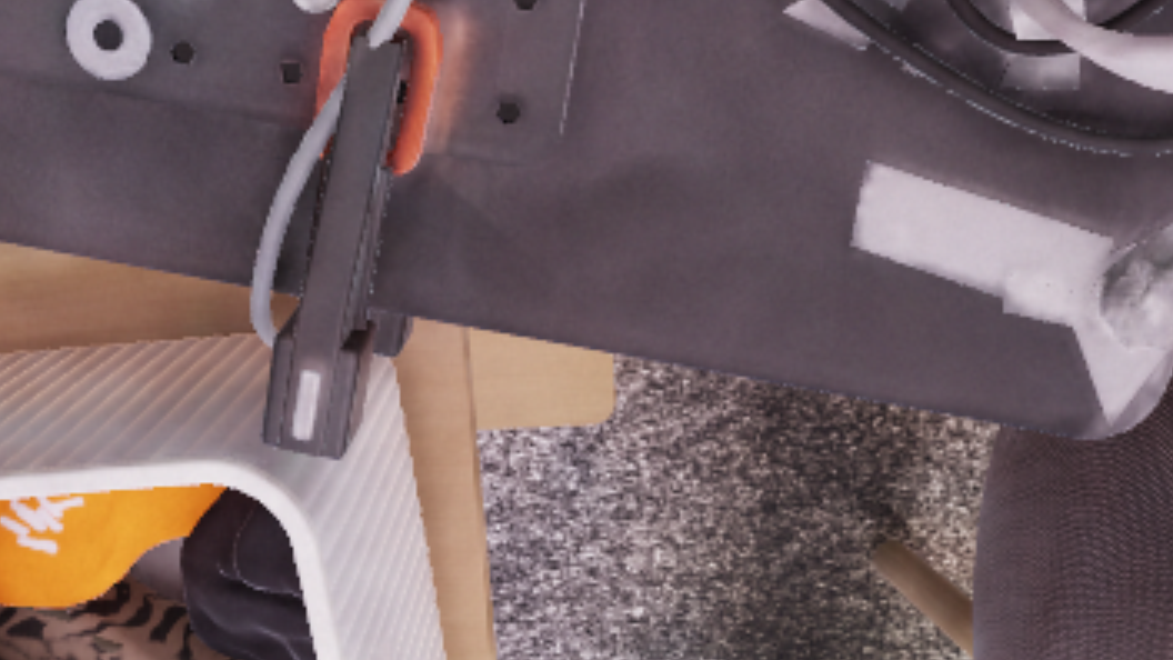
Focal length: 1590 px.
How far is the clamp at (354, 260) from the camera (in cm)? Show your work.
Actual size ≈ 9.4 cm
Opposite edges: (323, 456), (391, 40)
Size in pixels = √((391 − 323)² + (456 − 40)²) = 422 px
Depth = focal length × actual size ÷ size in pixels = 1590 × 9.4 ÷ 422 = 35.4 cm
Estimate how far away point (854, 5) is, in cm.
35.7
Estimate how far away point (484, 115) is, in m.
0.365
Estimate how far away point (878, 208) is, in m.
0.377
